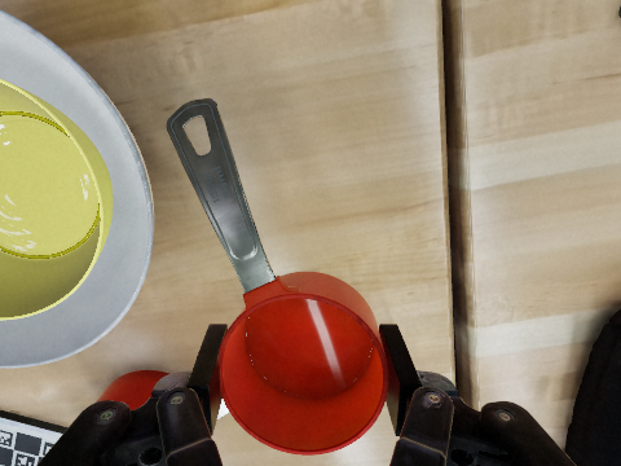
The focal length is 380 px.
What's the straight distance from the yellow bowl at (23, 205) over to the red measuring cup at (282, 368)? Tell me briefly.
Roughly 174mm.
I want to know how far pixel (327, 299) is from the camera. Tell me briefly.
About 130mm from the camera.
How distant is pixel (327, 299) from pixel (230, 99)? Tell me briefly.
Approximately 151mm.
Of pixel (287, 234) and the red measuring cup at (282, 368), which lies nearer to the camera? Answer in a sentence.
The nearer one is the red measuring cup at (282, 368).
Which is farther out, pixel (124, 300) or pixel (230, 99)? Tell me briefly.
Pixel (230, 99), I'd say.
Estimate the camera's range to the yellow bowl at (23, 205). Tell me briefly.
Roughly 209mm.
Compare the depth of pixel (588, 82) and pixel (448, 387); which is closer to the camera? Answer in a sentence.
Pixel (448, 387) is closer.
